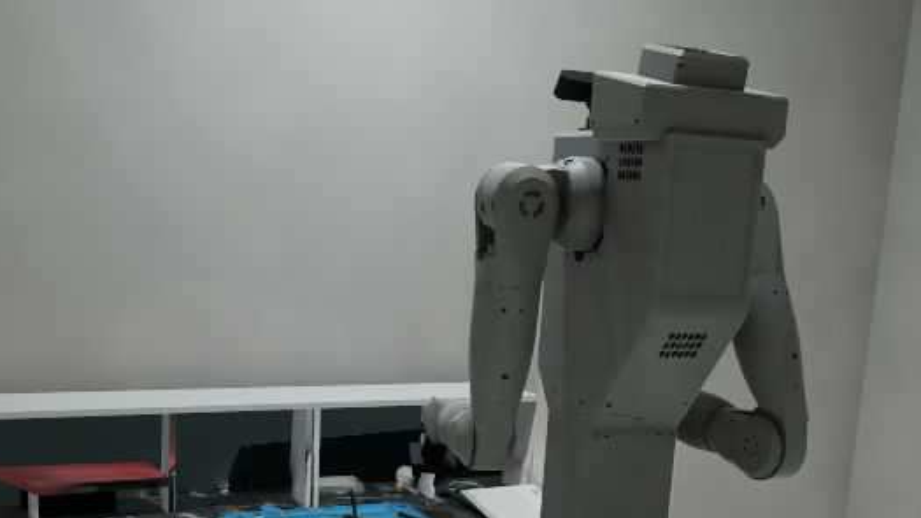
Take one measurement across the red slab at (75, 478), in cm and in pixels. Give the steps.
Actual size ≈ 32.2 cm
Endpoints: (5, 481), (164, 475)
Size in pixels = √((164 − 5)² + (481 − 475)²) = 159 px
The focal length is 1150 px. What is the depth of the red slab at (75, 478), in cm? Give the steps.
Distance = focal length × actual size ÷ size in pixels = 1150 × 32.2 ÷ 159 = 232.9 cm
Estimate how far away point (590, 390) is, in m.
1.950
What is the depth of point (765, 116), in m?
1.781
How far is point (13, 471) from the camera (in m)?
2.433
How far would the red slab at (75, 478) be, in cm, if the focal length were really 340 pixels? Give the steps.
Distance = focal length × actual size ÷ size in pixels = 340 × 32.2 ÷ 159 = 68.9 cm
